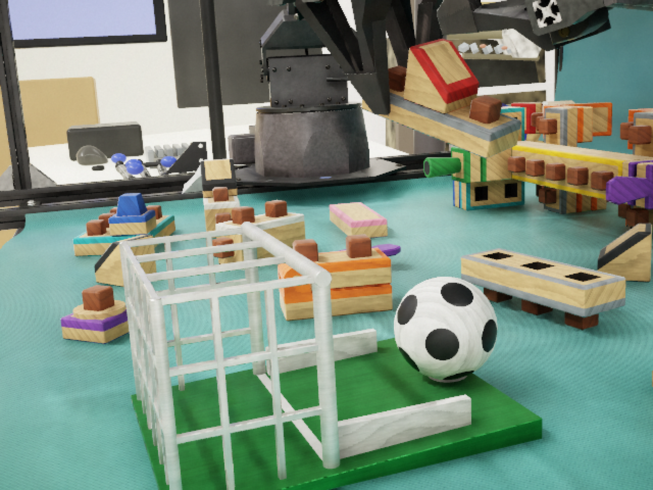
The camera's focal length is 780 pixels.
The football seen at (461, 337) is at a depth of 31.5 cm.
Measured from the camera, the purple-trimmed wooden block seen at (93, 324) is 42.9 cm away.
The depth of the spot at (415, 385) exceeds that of the toy soccer goal seen at (387, 421) by 5.2 cm.
